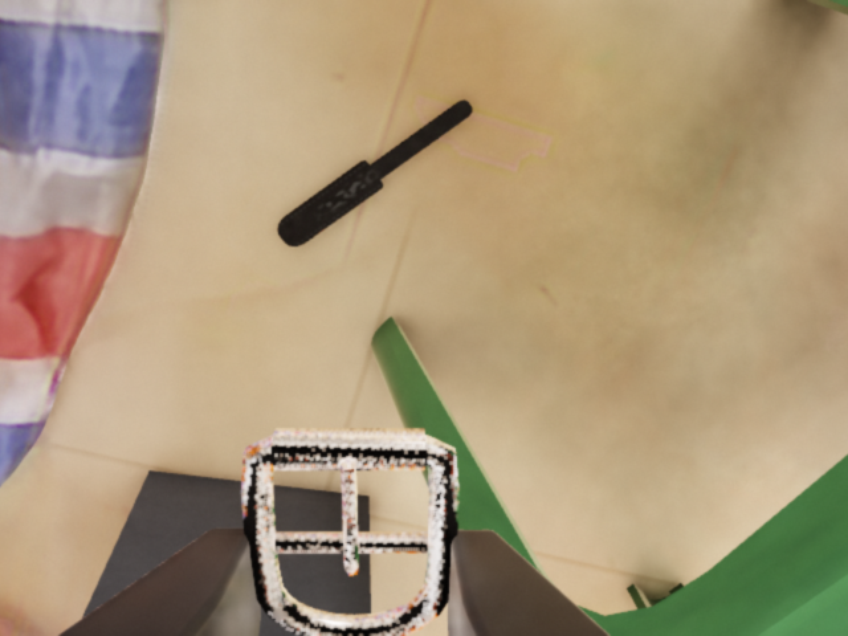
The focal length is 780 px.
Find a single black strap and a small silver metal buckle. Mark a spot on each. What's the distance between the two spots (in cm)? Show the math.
Single black strap: at (312, 224), depth ≈ 43.4 cm
Small silver metal buckle: at (257, 502), depth ≈ 6.7 cm
Offset across the image ≈ 7.7 cm
Depth offset = 43.4 - 6.7 = 36.7 cm
Total distance = sqrt(offset across the image^2 + depth offset^2) = sqrt(7.7^2 + 36.7^2) = 37.5 cm
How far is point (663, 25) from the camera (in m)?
0.407
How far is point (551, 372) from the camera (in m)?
0.479
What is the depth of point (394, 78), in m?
0.410
